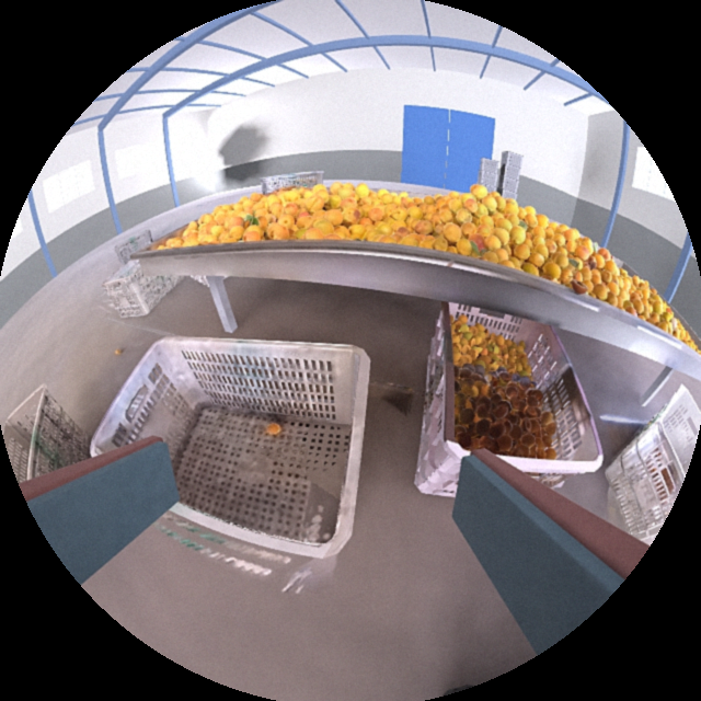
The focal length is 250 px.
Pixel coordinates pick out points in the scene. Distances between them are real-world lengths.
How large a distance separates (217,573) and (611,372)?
5.526ft

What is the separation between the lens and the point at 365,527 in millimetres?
441

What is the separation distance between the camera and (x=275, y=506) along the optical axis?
0.47 meters

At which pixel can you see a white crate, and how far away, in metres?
[131,280], 0.922 metres

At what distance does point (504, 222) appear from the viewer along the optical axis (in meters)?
0.40

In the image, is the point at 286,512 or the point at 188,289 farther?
the point at 188,289

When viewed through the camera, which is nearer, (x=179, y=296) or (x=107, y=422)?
(x=107, y=422)

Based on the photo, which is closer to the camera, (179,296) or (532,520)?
(532,520)

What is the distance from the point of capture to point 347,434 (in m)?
0.61

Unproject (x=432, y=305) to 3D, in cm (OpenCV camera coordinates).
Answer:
(37.3, -20.8, 107.4)

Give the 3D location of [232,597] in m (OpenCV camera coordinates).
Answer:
(-0.251, 0.526, 0.290)

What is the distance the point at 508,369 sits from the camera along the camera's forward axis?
0.58 m

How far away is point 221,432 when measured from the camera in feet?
1.99

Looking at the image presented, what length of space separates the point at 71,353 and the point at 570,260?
232.9cm

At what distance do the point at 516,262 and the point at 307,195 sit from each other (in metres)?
0.55

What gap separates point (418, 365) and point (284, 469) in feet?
1.73

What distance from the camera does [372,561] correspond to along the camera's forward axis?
1.251ft

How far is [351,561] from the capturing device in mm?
382

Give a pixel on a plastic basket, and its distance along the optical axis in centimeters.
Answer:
(433, 464), 39.6 centimeters
